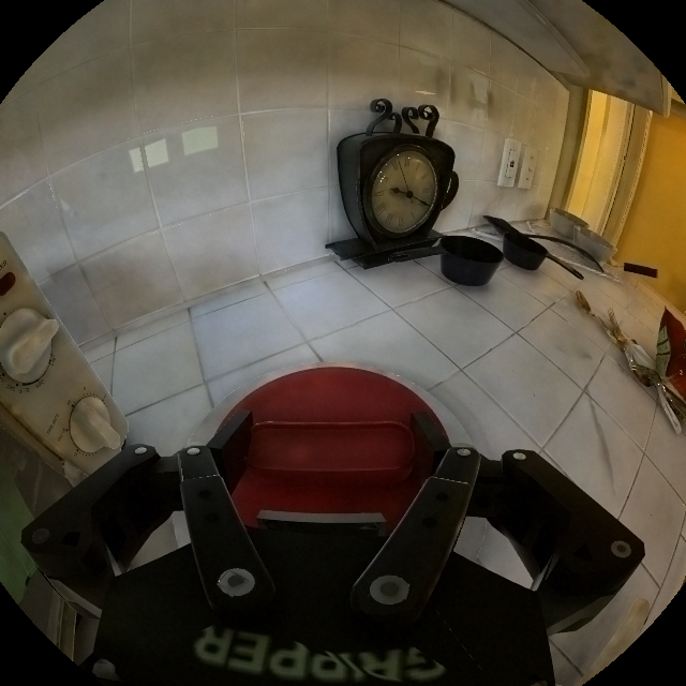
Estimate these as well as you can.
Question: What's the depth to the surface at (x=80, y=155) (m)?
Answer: around 0.160m

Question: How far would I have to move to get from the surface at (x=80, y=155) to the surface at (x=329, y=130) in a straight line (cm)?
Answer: around 29.5cm

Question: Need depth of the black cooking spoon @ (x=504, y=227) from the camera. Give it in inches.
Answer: around 21.7in

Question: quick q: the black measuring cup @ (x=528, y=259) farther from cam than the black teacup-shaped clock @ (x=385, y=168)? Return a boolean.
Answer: true

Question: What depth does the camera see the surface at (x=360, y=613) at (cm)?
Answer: around 2.9cm

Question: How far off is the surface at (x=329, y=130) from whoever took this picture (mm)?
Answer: around 294mm

